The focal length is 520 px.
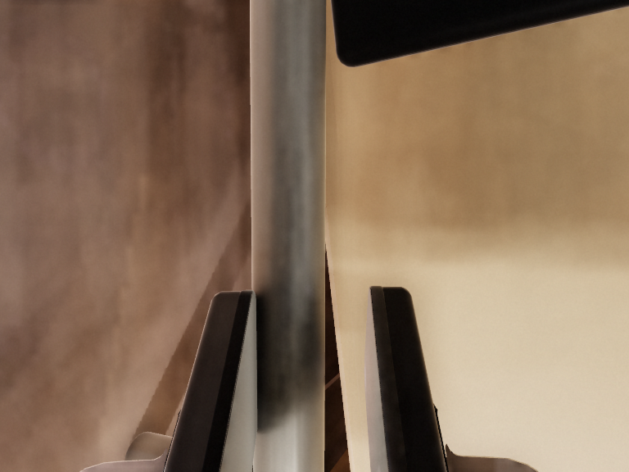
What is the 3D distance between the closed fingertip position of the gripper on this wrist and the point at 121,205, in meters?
0.041

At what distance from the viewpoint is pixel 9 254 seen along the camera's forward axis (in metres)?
0.075

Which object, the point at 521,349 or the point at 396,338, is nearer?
the point at 396,338

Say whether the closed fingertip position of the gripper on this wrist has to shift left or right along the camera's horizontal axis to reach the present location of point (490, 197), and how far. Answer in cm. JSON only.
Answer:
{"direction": "right", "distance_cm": 3.4}

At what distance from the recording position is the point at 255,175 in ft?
0.265

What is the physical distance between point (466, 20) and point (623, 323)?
0.198ft

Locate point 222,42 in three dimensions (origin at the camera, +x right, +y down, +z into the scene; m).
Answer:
(-0.021, -0.045, 0.122)

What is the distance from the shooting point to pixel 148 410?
0.103 meters

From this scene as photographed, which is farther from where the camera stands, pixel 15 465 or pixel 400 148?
pixel 400 148

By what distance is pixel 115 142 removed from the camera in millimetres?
93

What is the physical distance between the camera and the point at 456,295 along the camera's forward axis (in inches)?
4.01

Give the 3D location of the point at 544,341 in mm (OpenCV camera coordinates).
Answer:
(43, 20, 96)

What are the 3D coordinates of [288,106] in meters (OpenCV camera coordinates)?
(-0.004, -0.019, 0.077)

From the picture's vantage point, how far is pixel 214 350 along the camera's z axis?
6.9 centimetres

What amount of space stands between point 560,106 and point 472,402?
59 millimetres

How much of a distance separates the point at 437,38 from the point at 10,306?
0.269ft

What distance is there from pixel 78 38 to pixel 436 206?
0.228 feet

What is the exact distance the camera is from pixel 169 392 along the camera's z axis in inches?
4.28

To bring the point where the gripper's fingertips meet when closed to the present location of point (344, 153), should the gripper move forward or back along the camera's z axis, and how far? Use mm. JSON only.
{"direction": "forward", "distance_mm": 23}

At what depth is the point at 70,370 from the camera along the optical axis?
0.085 metres

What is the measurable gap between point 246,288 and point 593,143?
86 mm

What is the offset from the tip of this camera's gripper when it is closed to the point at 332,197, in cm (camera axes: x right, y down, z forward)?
(0.4, -2.4, 2.5)

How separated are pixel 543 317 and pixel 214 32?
9.3 cm

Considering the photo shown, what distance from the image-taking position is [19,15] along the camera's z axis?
75 millimetres

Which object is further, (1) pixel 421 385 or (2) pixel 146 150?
(2) pixel 146 150
